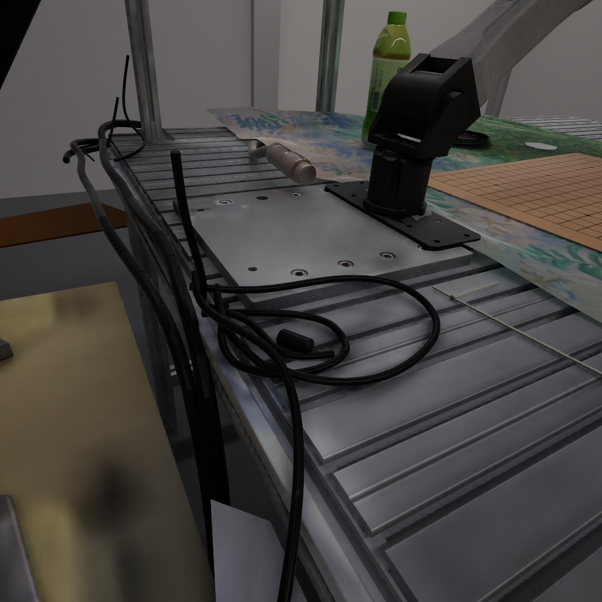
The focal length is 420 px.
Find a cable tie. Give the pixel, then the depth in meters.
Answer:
(452, 296), 0.341 meters

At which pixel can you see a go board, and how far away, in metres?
[535,196], 0.596 metres

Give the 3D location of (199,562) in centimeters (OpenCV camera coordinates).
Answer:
(-5.2, 13.5, 21.9)

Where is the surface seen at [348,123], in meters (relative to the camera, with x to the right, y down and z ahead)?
(0.111, -0.411, 0.985)

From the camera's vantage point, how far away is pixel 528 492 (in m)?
0.199

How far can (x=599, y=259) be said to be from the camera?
16.92 inches

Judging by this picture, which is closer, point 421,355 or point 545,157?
point 421,355

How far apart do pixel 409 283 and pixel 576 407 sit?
0.155 meters

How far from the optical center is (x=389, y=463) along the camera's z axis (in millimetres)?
208

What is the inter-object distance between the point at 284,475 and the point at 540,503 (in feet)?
0.390

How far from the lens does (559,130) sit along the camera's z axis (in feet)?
3.716

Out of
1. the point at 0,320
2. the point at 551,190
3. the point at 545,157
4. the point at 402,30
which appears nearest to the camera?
the point at 0,320

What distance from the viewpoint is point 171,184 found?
1.811ft

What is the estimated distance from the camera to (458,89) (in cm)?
40.1

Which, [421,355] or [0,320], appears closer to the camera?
[421,355]

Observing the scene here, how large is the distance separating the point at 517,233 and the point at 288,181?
0.300 metres

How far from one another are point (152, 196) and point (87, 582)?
0.406 meters

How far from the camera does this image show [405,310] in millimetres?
327

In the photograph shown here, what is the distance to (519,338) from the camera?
0.999 ft
